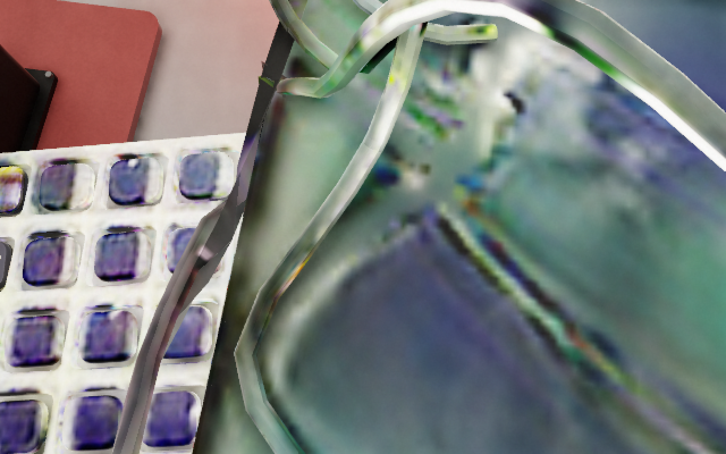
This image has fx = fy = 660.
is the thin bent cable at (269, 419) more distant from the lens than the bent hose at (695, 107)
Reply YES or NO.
YES
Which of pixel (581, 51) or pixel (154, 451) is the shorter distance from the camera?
Pixel (581, 51)
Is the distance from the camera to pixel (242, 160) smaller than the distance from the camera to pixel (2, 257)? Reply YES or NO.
YES
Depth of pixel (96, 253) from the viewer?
53.6 centimetres
